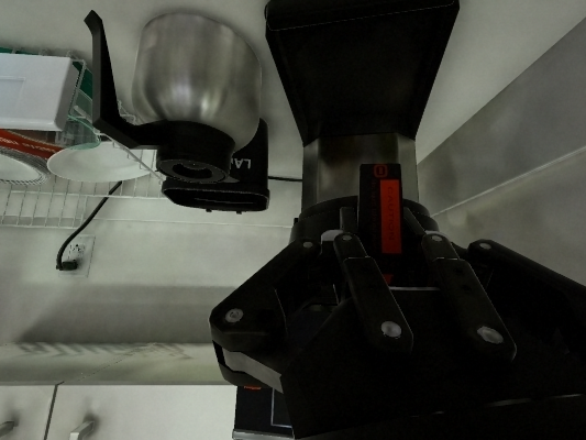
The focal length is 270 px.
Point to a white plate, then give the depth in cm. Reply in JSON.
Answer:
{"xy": [19, 171], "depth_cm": 70.1}

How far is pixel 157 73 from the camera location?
0.315 m

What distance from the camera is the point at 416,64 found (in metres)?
0.379

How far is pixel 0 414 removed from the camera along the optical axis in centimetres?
41.5

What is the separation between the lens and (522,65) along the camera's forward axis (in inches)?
14.84

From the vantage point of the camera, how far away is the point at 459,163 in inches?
20.89

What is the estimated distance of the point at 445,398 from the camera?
6.2 centimetres

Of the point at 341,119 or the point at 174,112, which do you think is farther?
the point at 341,119

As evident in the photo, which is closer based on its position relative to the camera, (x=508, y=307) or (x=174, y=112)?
(x=508, y=307)

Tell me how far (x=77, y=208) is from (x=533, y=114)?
39.46 inches

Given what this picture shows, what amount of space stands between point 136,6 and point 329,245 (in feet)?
1.272

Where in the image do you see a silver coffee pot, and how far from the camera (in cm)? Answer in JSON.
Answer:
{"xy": [185, 73], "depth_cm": 31.3}

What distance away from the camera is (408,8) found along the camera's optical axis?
0.281 meters

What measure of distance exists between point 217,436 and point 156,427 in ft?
0.294

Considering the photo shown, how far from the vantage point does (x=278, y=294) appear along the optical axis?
0.101 meters

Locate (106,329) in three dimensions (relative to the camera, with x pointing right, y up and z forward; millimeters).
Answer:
(-484, -285, 741)

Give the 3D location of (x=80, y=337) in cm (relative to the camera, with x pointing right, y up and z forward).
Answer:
(-54.3, -30.1, 73.5)

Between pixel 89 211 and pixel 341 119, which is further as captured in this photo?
pixel 89 211

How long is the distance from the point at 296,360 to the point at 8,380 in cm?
63.1
